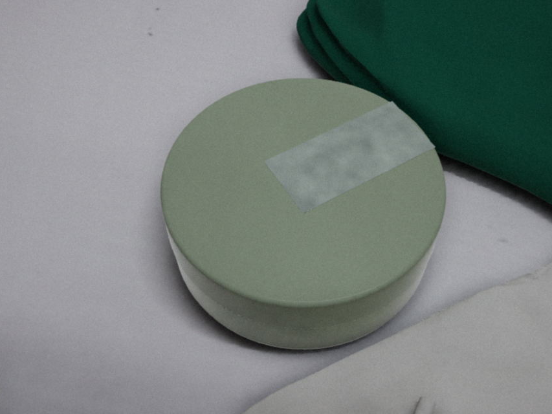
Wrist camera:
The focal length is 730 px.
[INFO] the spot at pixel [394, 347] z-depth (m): 0.19
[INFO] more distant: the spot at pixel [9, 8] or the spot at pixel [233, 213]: spot at pixel [9, 8]
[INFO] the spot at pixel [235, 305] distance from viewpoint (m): 0.18
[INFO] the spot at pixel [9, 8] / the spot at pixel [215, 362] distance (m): 0.17
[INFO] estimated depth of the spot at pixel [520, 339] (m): 0.19
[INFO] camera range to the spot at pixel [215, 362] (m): 0.19
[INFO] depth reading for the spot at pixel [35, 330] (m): 0.20
